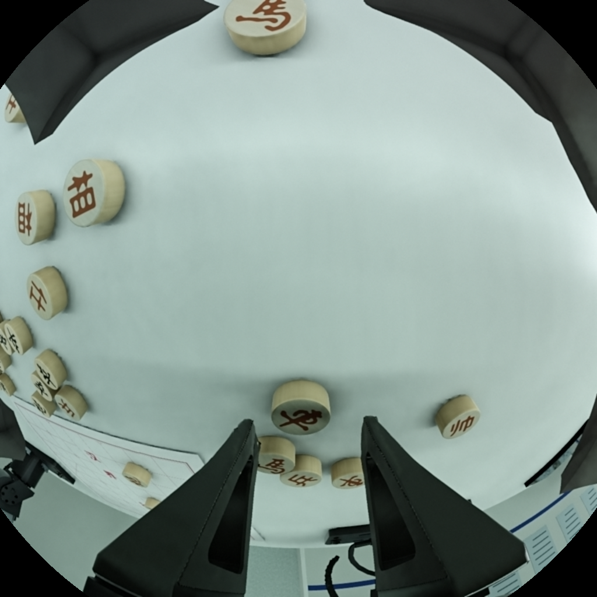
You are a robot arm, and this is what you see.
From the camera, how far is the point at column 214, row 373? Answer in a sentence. The depth of the point at column 214, row 373 is 103 millimeters.
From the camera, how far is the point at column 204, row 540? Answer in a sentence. The depth of the point at column 204, row 540 is 33 millimeters.
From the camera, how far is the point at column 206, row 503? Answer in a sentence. The depth of the point at column 206, row 503 is 43 millimeters.
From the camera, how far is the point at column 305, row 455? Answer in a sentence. The depth of the point at column 305, row 455 is 125 millimeters.
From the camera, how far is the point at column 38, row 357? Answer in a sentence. The depth of the point at column 38, row 357 is 93 millimeters.
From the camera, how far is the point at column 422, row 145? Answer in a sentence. The depth of the point at column 422, row 145 is 66 millimeters.
